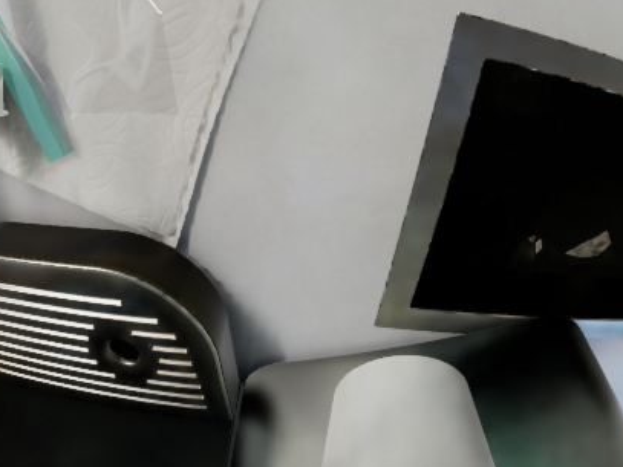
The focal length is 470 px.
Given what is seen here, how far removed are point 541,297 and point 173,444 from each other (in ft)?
0.849

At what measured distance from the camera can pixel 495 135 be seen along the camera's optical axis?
411mm

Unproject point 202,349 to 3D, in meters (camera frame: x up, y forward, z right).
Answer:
(-0.063, 0.243, -0.059)

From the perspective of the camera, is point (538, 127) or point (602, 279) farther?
point (538, 127)

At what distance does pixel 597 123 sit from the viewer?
394 mm

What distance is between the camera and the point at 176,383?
263 mm

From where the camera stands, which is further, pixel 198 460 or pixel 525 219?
pixel 525 219

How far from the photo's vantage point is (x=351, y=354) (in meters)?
0.290

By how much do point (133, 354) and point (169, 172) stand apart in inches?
4.31

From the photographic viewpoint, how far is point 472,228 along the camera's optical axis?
42.4 cm

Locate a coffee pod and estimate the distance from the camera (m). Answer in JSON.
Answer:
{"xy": [397, 427], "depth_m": 0.093}

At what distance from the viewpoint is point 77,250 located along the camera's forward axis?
22.8 cm

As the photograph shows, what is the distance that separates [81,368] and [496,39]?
0.979ft

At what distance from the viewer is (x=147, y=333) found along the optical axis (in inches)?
9.44

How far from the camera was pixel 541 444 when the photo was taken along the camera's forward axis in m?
0.199

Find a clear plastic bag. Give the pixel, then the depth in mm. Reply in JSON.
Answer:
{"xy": [60, 11], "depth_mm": 151}

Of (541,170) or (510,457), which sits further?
(541,170)

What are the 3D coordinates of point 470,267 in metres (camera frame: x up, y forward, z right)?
(-0.025, 0.313, 0.111)

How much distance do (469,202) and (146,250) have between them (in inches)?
12.00

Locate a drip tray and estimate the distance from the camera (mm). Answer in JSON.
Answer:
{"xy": [166, 355], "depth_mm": 246}
